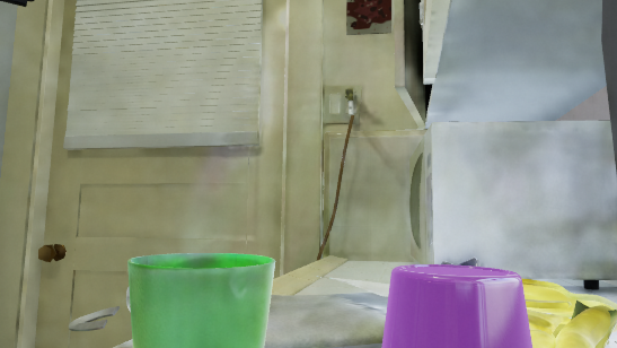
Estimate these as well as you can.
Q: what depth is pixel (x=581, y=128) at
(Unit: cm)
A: Depth: 72.8 centimetres.
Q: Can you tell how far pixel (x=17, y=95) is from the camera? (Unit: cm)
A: The camera is 151.7 centimetres from pixel (x=17, y=95).
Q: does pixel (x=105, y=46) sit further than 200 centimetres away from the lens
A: no
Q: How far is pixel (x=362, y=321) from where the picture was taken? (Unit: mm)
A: Maybe 409 millimetres.
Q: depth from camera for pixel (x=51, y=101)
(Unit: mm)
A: Its depth is about 1540 millimetres.
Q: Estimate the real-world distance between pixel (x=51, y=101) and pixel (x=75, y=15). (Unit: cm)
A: About 30.0 centimetres, straight-line.
